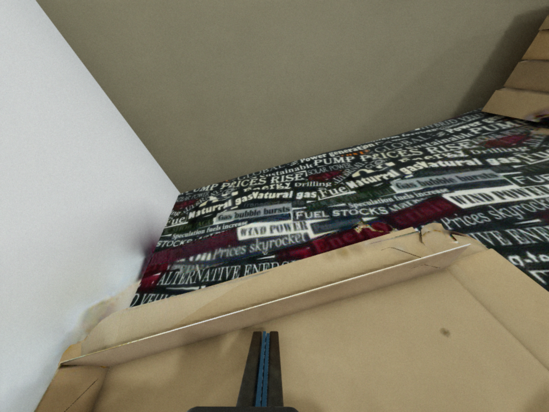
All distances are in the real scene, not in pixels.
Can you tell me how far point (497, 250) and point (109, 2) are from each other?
1.989 feet

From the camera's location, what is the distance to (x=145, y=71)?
29.2 centimetres

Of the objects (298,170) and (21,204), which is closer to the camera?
(21,204)

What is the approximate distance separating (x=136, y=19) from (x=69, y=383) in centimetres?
43.7

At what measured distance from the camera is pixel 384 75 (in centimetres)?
35.0

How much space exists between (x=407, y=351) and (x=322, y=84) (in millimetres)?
420

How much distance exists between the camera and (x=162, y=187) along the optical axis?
0.396 m

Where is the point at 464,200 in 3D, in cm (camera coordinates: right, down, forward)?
(28.3, -0.8, 24.9)

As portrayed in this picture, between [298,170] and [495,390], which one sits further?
[298,170]

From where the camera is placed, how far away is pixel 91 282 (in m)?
0.214

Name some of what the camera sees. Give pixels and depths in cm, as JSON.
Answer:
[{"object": "tan cardboard", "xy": [121, 320], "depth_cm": 16.6}]

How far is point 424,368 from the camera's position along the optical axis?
0.110 metres

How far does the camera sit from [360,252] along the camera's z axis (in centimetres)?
16.9

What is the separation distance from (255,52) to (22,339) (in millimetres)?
465

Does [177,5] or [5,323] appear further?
[177,5]

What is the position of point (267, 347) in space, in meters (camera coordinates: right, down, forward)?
(-0.004, 0.087, 0.103)

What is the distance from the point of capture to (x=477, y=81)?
15.24 inches

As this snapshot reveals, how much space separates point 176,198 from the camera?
440 mm
